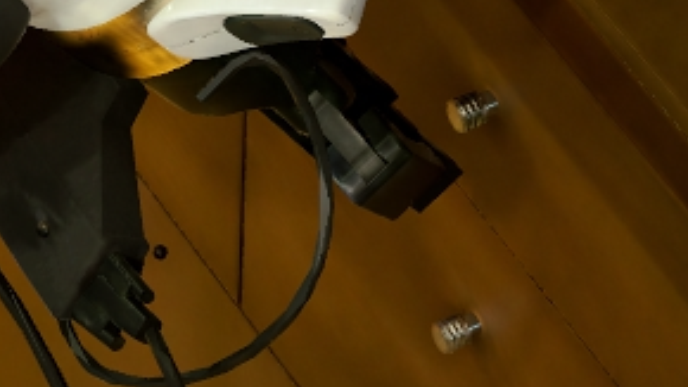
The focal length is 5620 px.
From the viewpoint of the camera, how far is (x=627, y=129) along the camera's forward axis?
195.5 cm

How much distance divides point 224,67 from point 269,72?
46 millimetres

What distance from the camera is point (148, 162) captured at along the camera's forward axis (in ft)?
7.845

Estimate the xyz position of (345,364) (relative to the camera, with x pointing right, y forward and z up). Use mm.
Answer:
(0, 2273, -69)

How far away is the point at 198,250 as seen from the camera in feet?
7.795

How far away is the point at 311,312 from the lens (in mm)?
2285

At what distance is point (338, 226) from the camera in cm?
222.5

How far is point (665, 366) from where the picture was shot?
1993 millimetres

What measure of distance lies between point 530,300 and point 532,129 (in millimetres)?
86

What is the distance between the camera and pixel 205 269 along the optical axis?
2.376m

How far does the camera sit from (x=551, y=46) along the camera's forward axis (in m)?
1.981

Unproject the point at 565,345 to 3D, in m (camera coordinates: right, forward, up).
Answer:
(0.082, 2.066, -0.056)

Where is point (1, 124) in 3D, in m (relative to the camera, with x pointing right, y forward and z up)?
(-0.115, 1.882, 0.023)

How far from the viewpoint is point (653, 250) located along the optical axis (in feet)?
6.449

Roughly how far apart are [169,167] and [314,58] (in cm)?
47.1

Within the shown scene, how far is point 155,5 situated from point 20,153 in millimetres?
83
